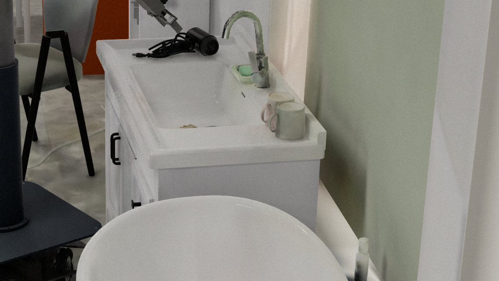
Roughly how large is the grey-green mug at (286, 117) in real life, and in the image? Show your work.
Physical span ≈ 11.7 cm
Endpoints: (286, 101), (286, 140)
Span in pixels = 140 - 101 = 39 px
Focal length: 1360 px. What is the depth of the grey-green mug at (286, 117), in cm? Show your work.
Depth = focal length * physical span / span in pixels = 1360 * 11.7 / 39 = 408.0 cm
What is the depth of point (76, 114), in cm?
540.1
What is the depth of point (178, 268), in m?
3.691
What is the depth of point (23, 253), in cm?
436.7
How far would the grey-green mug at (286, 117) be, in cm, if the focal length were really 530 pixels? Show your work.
Depth = focal length * physical span / span in pixels = 530 * 11.7 / 39 = 159.0 cm
